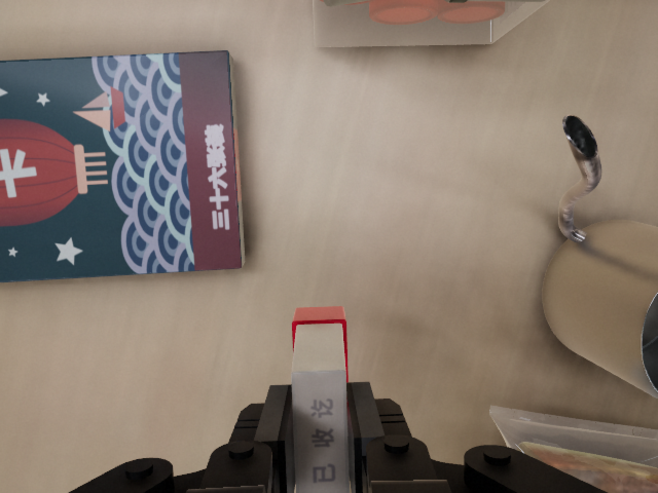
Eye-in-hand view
**Question:** Compute the depth of the point at (605, 388) in camera coordinates.
(A) 3 in
(B) 23 in
(C) 5 in
(D) 11 in
**Answer:** (D)

**Question:** Estimate how far from the lens the silver metal container at (609, 263) is.
(A) 17 in
(B) 9 in
**Answer:** (B)

**Question:** What's the camera depth reading for the point at (141, 413)?
(A) 11 in
(B) 18 in
**Answer:** (A)

**Question:** Could you tell me how far apart the silver metal container at (609, 263) and the point at (141, 413) really are?
(A) 5 in
(B) 9 in
(C) 17 in
**Answer:** (B)

